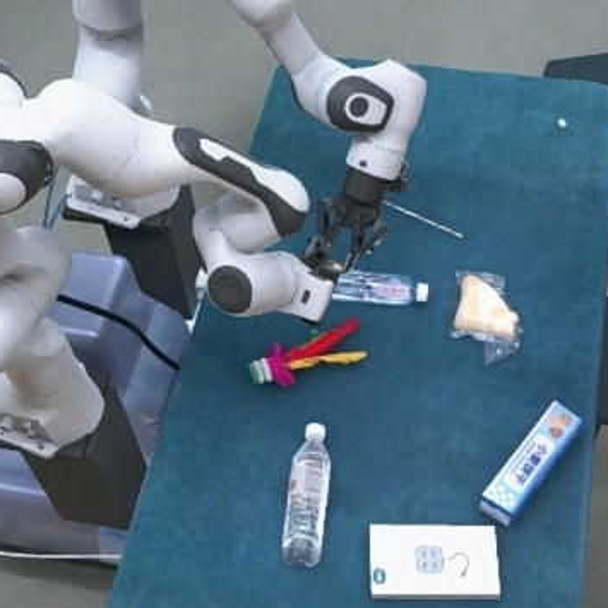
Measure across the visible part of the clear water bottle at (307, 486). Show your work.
True size ≈ 22.0 cm
Opposite edges: (299, 566), (314, 433)
Size in the image = √((314 − 299)² + (566 − 433)²) = 134 px
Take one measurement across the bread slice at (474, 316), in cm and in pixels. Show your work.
True size ≈ 12.1 cm
Opposite edges: (450, 313), (520, 322)
Size in the image = √((520 − 450)² + (322 − 313)²) = 71 px
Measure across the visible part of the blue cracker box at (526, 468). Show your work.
True size ≈ 21.8 cm
Opposite edges: (491, 516), (570, 411)
Size in the image = √((570 − 491)² + (516 − 411)²) = 131 px
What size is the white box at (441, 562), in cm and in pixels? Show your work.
True size ≈ 19.2 cm
Opposite edges: (370, 562), (496, 562)
Size in the image = 496 − 370 = 126 px
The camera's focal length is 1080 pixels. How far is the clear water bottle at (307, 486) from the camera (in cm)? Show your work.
Depth = focal length × true size ÷ size in the image = 1080 × 22.0 ÷ 134 = 177.3 cm
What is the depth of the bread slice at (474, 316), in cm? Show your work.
Depth = focal length × true size ÷ size in the image = 1080 × 12.1 ÷ 71 = 184.1 cm
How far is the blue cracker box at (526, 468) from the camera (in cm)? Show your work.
Depth = focal length × true size ÷ size in the image = 1080 × 21.8 ÷ 131 = 179.7 cm
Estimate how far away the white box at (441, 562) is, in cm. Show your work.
Depth = focal length × true size ÷ size in the image = 1080 × 19.2 ÷ 126 = 164.6 cm
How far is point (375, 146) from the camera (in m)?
1.736
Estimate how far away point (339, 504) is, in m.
1.747
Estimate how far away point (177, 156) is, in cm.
139.5
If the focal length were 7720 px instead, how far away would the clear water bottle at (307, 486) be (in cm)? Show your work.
Depth = focal length × true size ÷ size in the image = 7720 × 22.0 ÷ 134 = 1267.5 cm
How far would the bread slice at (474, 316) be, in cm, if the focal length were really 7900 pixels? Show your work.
Depth = focal length × true size ÷ size in the image = 7900 × 12.1 ÷ 71 = 1346.3 cm
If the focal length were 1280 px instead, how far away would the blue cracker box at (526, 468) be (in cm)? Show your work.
Depth = focal length × true size ÷ size in the image = 1280 × 21.8 ÷ 131 = 213.0 cm
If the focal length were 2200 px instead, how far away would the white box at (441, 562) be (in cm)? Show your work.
Depth = focal length × true size ÷ size in the image = 2200 × 19.2 ÷ 126 = 335.2 cm
